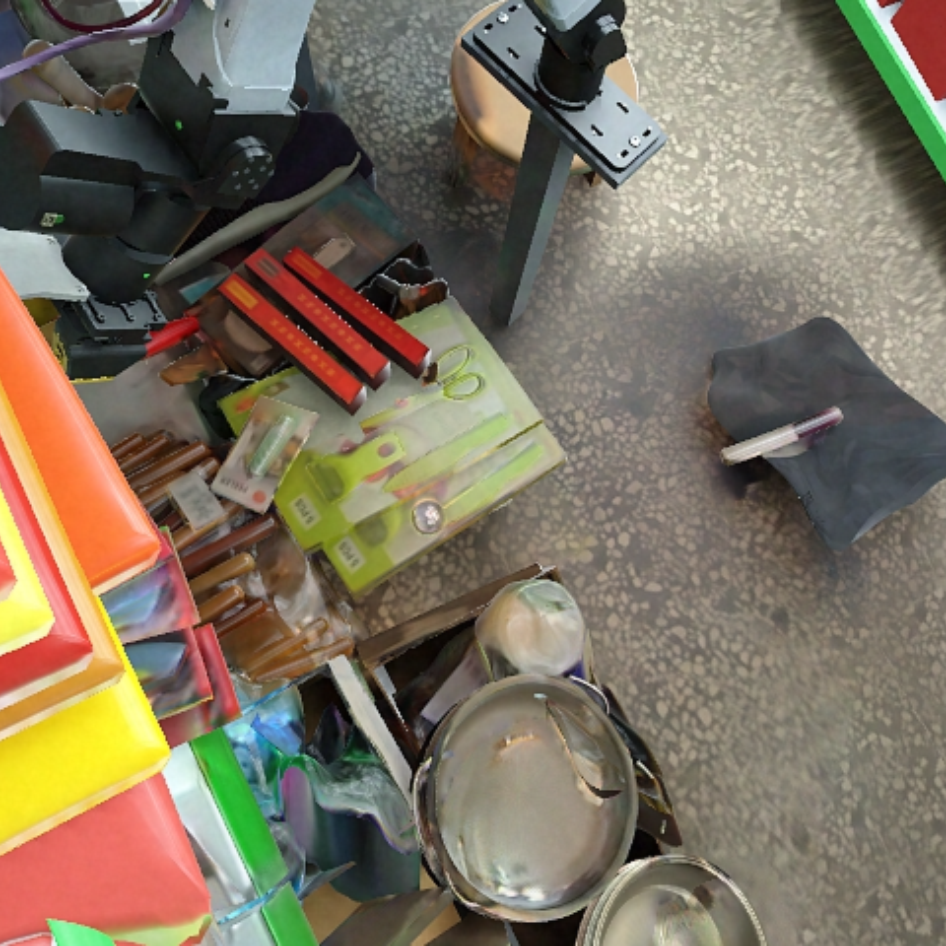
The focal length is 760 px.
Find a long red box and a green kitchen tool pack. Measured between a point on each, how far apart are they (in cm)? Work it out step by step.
Long red box: pixel (308, 347), depth ≈ 89.4 cm
Green kitchen tool pack: pixel (395, 442), depth ≈ 94.1 cm
Gap in the image plane ≈ 14.3 cm
Depth gap = 94.1 - 89.4 = 4.7 cm
Distance = √(gap in the image plane² + depth gap²) = √(14.3² + 4.7²) = 15.1 cm
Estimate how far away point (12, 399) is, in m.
0.313
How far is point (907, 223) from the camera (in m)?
1.471
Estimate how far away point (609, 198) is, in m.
1.344
